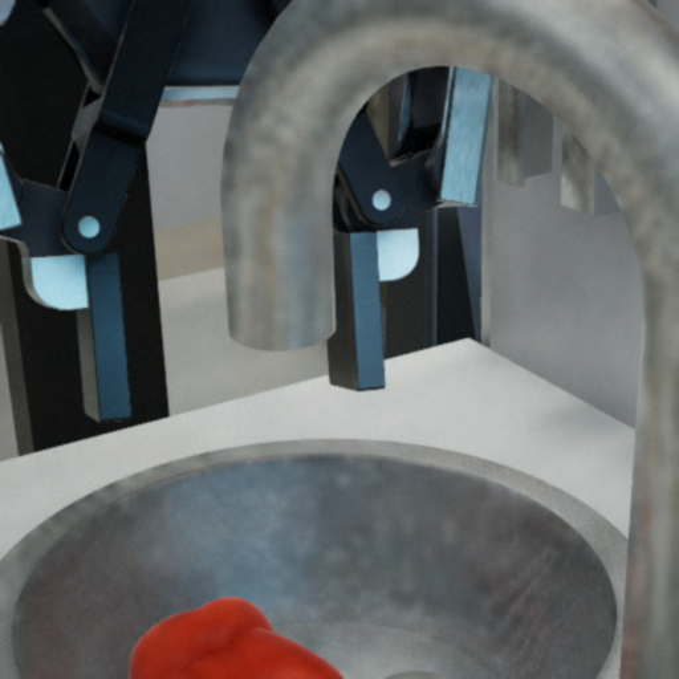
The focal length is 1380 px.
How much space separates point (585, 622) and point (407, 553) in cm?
6.7

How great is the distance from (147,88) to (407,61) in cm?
10.4

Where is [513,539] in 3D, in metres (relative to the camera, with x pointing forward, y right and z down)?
(0.372, 0.047, 0.054)

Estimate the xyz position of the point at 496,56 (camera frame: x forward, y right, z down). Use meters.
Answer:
(0.189, 0.021, -0.039)

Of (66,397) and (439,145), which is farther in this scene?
(66,397)

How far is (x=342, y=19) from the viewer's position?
20.4cm

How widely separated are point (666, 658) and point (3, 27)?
0.57m

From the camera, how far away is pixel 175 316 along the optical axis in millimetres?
1721

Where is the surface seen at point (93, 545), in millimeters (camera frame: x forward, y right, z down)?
(365, -65, 54)

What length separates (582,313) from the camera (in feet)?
1.37

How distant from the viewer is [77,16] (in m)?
0.30

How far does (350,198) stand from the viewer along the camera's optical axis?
0.32m

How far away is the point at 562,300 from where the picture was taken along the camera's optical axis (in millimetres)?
425

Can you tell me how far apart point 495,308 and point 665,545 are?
0.26m

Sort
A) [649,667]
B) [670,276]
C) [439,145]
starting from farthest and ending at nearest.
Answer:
[439,145] → [649,667] → [670,276]

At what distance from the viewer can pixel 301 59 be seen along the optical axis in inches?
8.33

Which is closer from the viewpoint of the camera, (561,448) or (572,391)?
(561,448)

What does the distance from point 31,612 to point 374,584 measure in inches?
4.11

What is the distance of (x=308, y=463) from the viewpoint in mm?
395

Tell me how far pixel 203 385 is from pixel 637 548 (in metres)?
1.34

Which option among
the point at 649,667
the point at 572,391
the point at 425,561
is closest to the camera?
the point at 649,667

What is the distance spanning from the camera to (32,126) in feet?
2.33

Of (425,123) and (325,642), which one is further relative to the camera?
(325,642)
